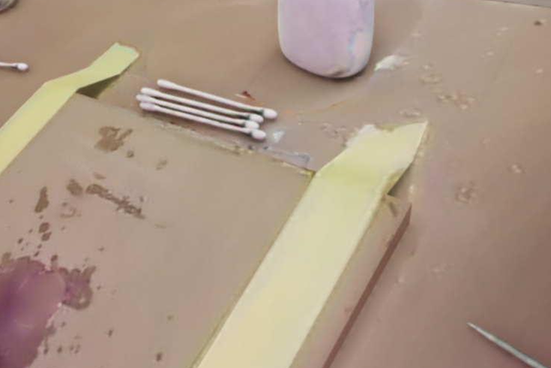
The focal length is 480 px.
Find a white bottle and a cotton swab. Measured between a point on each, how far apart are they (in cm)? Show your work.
White bottle: at (339, 22), depth: about 20.2 cm
Cotton swab: at (161, 82), depth: about 24.9 cm
Gap in the image plane: about 8.2 cm
Depth gap = 24.9 - 20.2 = 4.7 cm
Distance = sqrt(gap in the image plane^2 + depth gap^2) = sqrt(8.2^2 + 4.7^2) = 9.5 cm
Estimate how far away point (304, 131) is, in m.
0.211
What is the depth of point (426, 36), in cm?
23.1
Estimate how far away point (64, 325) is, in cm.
16.6
